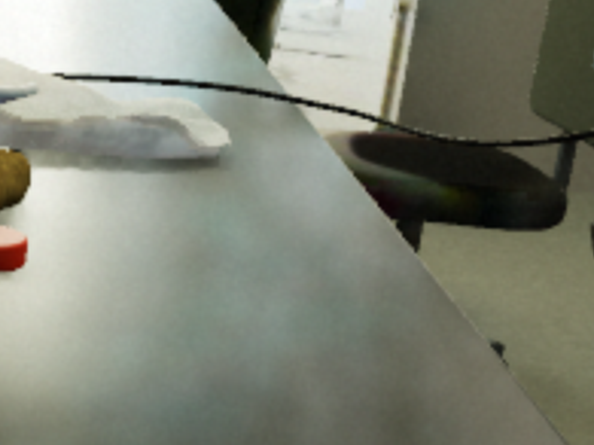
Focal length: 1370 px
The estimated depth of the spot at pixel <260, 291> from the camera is 546 mm.
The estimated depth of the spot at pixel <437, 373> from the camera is 481 mm.
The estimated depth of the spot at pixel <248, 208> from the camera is 682 mm.
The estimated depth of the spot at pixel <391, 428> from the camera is 423 mm.
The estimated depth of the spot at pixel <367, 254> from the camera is 628 mm.
